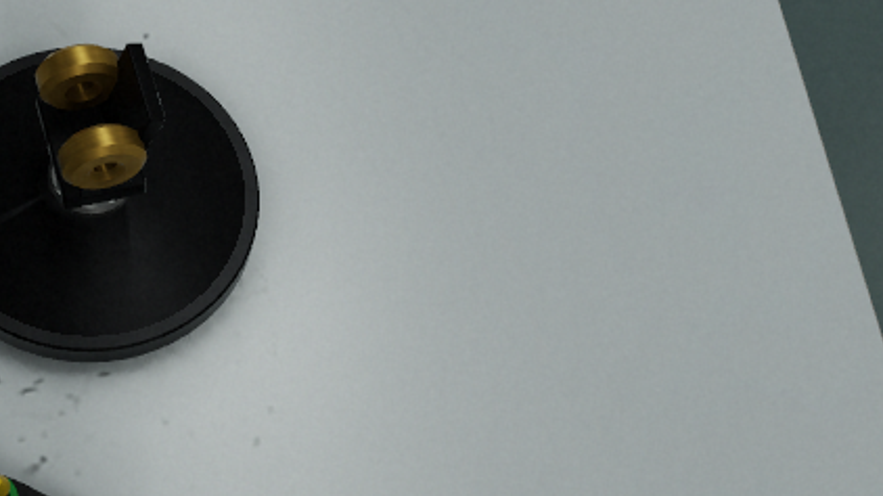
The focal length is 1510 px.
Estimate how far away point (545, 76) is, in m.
0.67
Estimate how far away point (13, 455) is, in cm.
55.9
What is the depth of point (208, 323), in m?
0.59
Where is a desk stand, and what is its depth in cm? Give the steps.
Location: (44, 151)
Edges: (49, 50), (127, 359)
Size in the image = √((127 - 49)² + (359 - 50)²) = 319 px
True size ≈ 12.0 cm
Distance from the camera = focal length · true size / size in the image = 1510 · 12.0 / 319 = 56.8 cm
